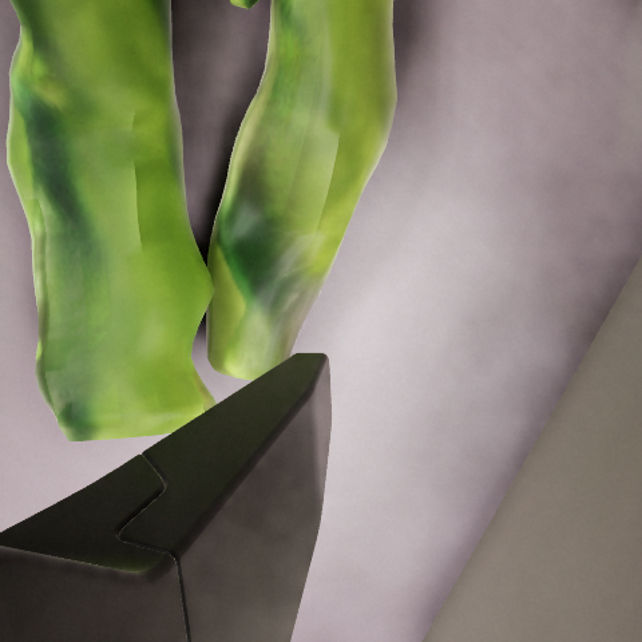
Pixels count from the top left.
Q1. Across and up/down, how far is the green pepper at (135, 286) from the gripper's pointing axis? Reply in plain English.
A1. The in-plane displacement from the gripper axis to the green pepper at (135, 286) amounts to 0.074 m to the left and 0.022 m down.

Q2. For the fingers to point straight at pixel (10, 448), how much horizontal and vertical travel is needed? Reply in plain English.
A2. You point straight at pixel (10, 448) after moving 0.122 m to the left and 0.079 m down.

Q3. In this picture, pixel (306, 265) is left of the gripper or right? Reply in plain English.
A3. With the gripper as reference, pixel (306, 265) sits to the left.

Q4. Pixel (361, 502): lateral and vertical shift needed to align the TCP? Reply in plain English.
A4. For the TCP to aim directly at pixel (361, 502), the required in-plane correction is 0.027 m to the left and 0.106 m down.

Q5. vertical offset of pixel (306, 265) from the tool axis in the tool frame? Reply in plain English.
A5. The up/down offset of pixel (306, 265) from the tool axis, in the tool frame, is 0.023 m down.

